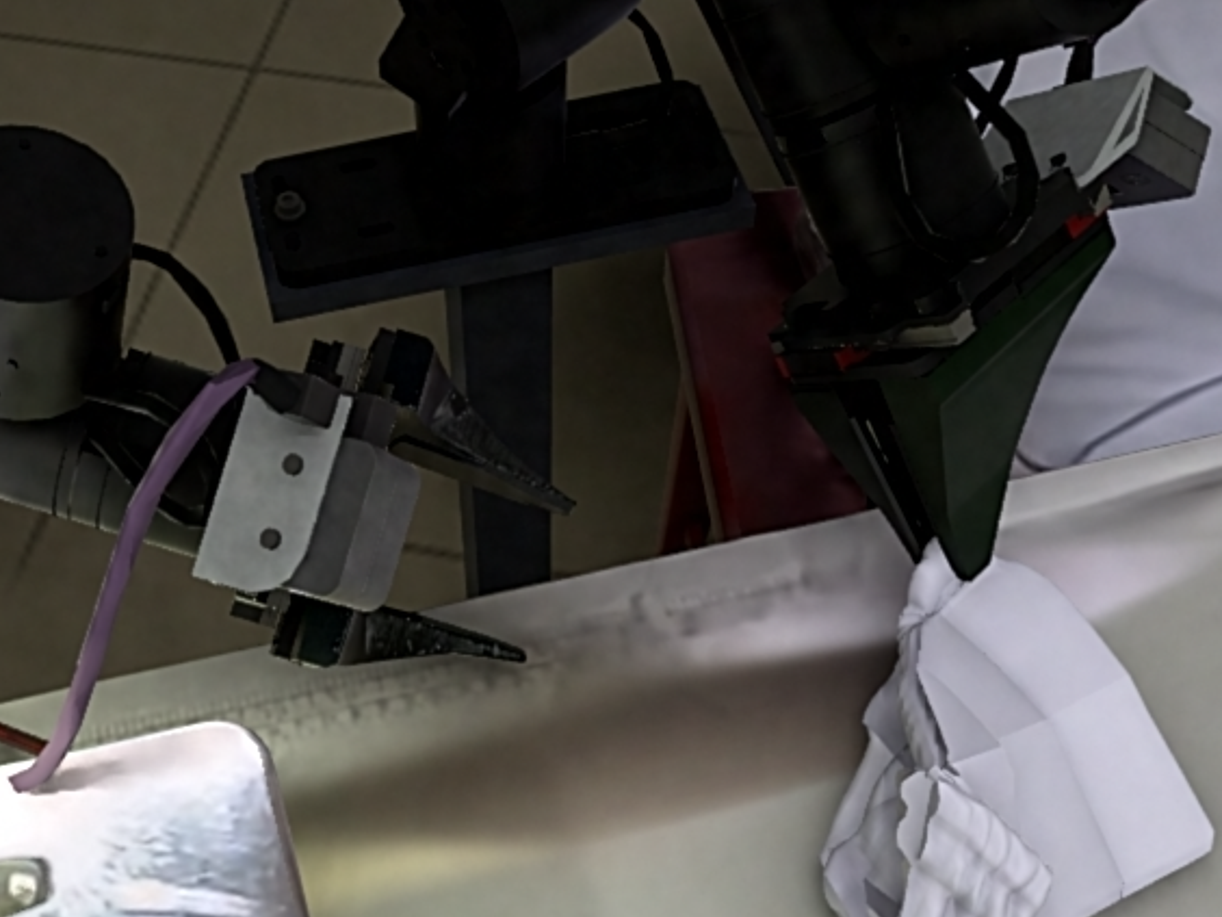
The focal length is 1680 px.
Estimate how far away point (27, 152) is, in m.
0.444
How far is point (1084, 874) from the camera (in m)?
0.516
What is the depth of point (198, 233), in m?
1.770
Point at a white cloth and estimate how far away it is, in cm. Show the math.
Location: (995, 694)
Opposite edges: (827, 832), (1122, 665)
Span in the image = √((1122 - 827)² + (832 - 665)²) = 339 px
Physical span ≈ 10.7 cm
Distance from the camera = focal length · physical span / span in the image = 1680 · 10.7 / 339 = 53.0 cm
